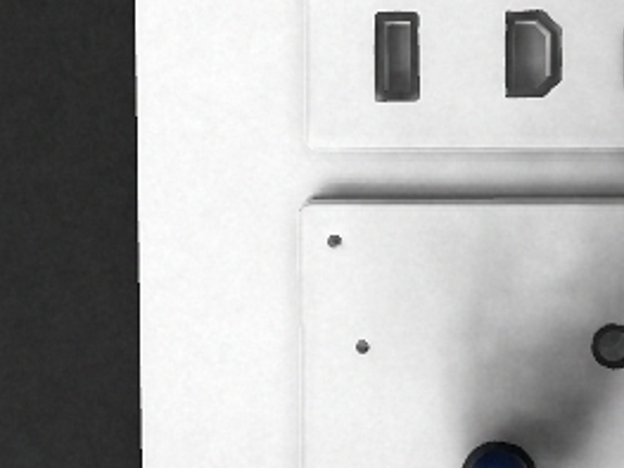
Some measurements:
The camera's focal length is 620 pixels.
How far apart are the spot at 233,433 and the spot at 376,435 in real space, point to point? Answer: 4.4 centimetres
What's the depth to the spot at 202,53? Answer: 18.3 centimetres
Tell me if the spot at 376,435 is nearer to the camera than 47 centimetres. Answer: yes
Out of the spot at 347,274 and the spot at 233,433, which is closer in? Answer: the spot at 347,274
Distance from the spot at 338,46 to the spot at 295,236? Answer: 5.7 centimetres
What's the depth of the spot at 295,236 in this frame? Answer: 18.9 centimetres
